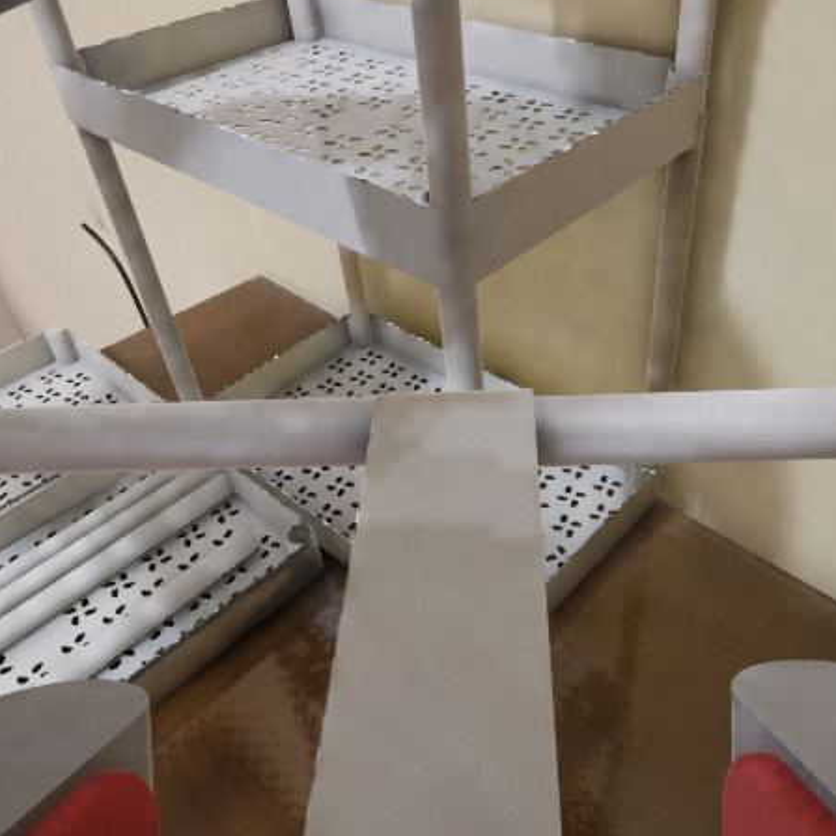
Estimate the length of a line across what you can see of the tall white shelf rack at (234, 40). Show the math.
Real size ~ 34.6 cm
Edge pixels: (78, 134), (703, 134)
Size in the image = 703 - 78 = 625 px
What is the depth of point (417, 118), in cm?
45.1
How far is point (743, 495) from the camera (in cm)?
53.9
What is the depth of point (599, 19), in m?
0.44
